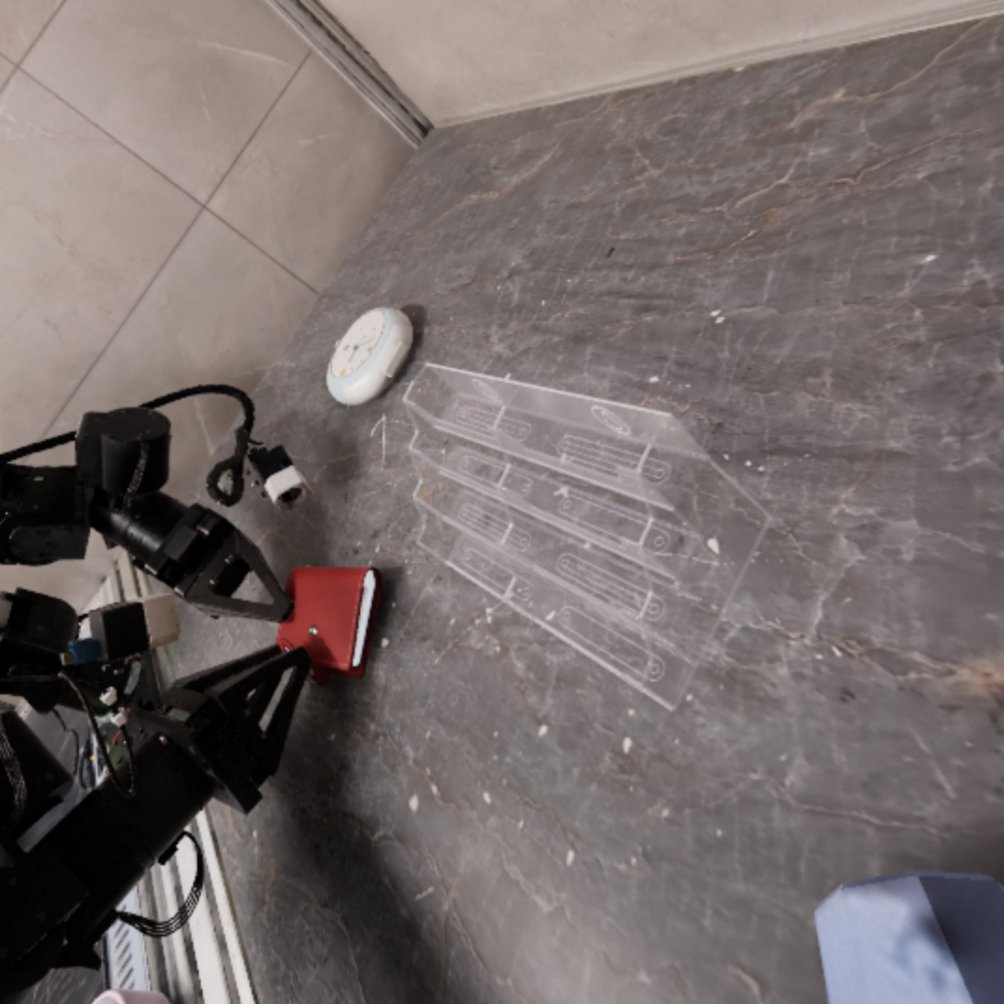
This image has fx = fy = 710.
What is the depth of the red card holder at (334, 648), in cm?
52.9
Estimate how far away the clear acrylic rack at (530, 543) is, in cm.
41.5
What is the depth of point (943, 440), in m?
0.305
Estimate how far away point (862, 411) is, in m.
0.337
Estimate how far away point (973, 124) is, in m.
0.373
